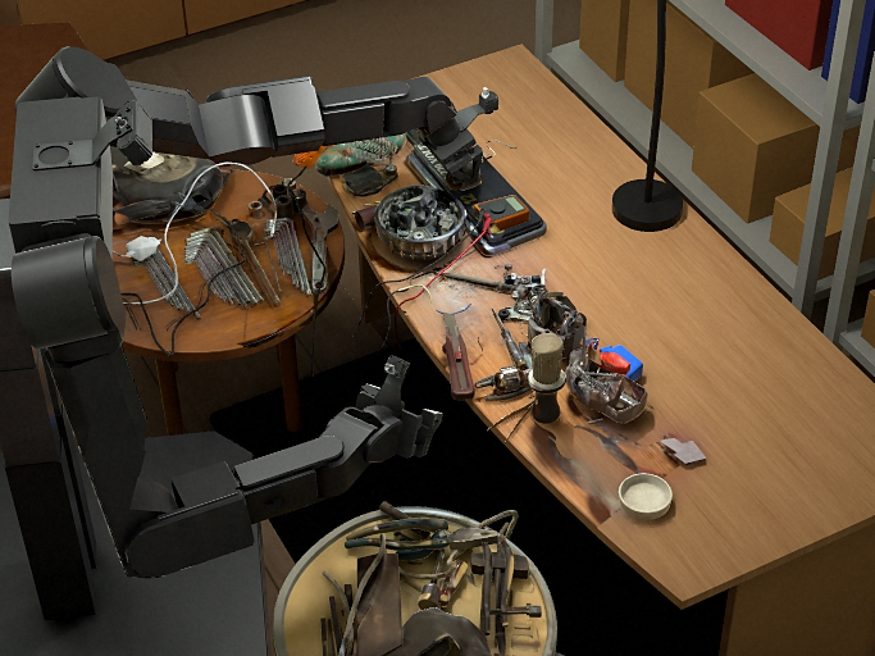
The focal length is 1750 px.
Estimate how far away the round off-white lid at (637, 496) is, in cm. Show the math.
Real size ~ 7.6 cm
Endpoints: (618, 496), (672, 496)
Size in pixels = 672 - 618 = 54 px
Distance = focal length * real size / size in pixels = 1750 * 7.6 / 54 = 246.3 cm
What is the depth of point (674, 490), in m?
2.50
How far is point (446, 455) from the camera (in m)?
3.29
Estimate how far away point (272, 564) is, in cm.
311.3
